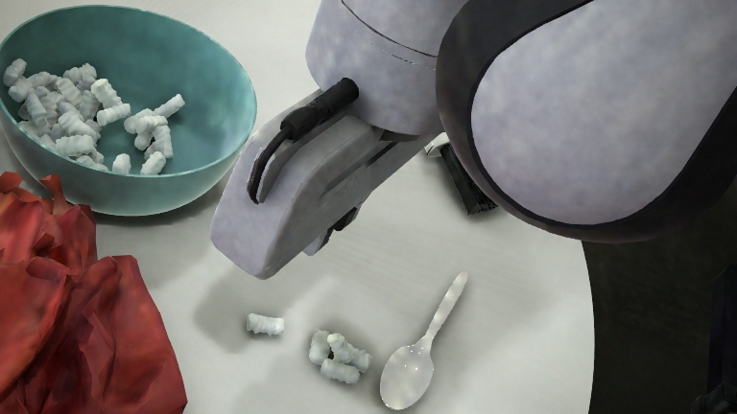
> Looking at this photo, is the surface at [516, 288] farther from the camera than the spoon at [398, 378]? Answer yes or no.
yes
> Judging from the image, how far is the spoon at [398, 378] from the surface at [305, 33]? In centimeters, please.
about 37.0 cm
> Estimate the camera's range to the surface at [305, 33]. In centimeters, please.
about 78.3 cm
